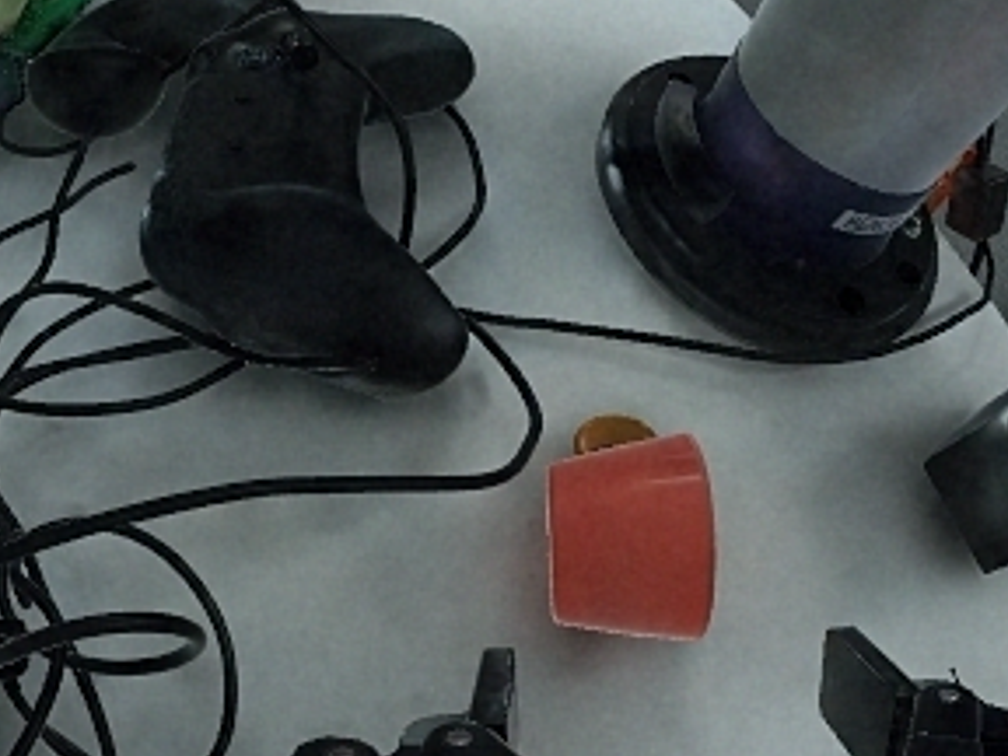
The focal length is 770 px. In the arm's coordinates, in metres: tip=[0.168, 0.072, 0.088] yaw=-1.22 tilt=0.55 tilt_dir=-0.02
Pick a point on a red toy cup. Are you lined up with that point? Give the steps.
Red toy cup: at (614, 575)
Going straight down, the gripper lands at: (596, 686)
Offset right in the image ≈ -0.007 m (as if seen from straight overhead; perspective puts the point's pixel right of the landing spot)
Offset up in the image ≈ 0.025 m
Image right, in the arm's axes = (cos(yaw), sin(yaw)) = (cos(-1.22), sin(-1.22)) = (0.344, -0.939)
Image up, in the arm's axes = (-sin(yaw), cos(yaw)) = (0.939, 0.344)
Move = offset right × image right + offset up × image up = -0.007 × (0.344, -0.939) + 0.025 × (0.939, 0.344) = (0.021, 0.015) m
Goal = tip + move = (0.168, 0.072) + (0.021, 0.015) = (0.189, 0.087) m
Length of the move = √(0.021² + 0.015²) = 0.026 m
Lined up (within 0.02 m)? 0.026 ≥ 0.02, so no
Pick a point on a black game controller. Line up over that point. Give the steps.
Black game controller: at (211, 215)
Going straight down, the gripper lands at: (596, 686)
Offset right in the image ≈ -0.118 m
Offset up in the image ≈ 0.122 m
Image right, in the arm's axes = (cos(yaw), sin(yaw)) = (cos(-1.22), sin(-1.22)) = (0.344, -0.939)
Image up, in the arm's axes = (-sin(yaw), cos(yaw)) = (0.939, 0.344)
Move = offset right × image right + offset up × image up = -0.118 × (0.344, -0.939) + 0.122 × (0.939, 0.344) = (0.074, 0.153) m
Goal = tip + move = (0.168, 0.072) + (0.074, 0.153) = (0.242, 0.225) m
Length of the move = √(0.074² + 0.153²) = 0.170 m
Already lined up (within 0.02 m)? 0.170 ≥ 0.02, so no
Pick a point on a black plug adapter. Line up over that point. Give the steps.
Black plug adapter: at (1006, 509)
Going straight down, the gripper lands at: (596, 686)
Offset right in the image ≈ 0.144 m
Offset up in the image ≈ 0.045 m
Image right, in the arm's axes = (cos(yaw), sin(yaw)) = (cos(-1.22), sin(-1.22)) = (0.344, -0.939)
Image up, in the arm's axes = (-sin(yaw), cos(yaw)) = (0.939, 0.344)
Move = offset right × image right + offset up × image up = 0.144 × (0.344, -0.939) + 0.045 × (0.939, 0.344) = (0.092, -0.120) m
Goal = tip + move = (0.168, 0.072) + (0.092, -0.120) = (0.260, -0.048) m
Length of the move = √(0.092² + (-0.120)²) = 0.151 m
Already lined up (within 0.02 m)? 0.151 ≥ 0.02, so no
